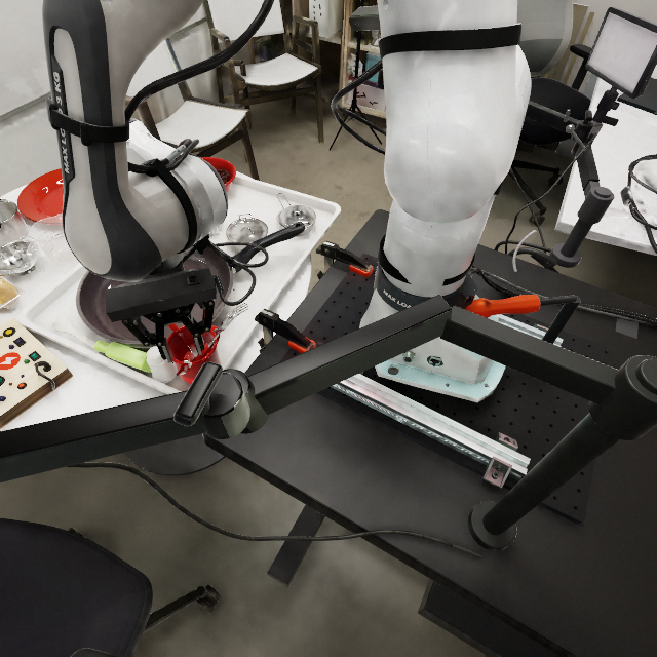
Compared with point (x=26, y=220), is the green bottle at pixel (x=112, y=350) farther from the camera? no
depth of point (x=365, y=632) approx. 121.2 cm
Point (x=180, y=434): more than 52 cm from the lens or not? no
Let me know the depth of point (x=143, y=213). approx. 42.8 cm
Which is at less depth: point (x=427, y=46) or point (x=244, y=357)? point (x=427, y=46)
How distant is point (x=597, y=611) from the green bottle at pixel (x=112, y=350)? approx. 82.9 cm
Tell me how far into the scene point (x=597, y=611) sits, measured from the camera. approx. 50.1 cm
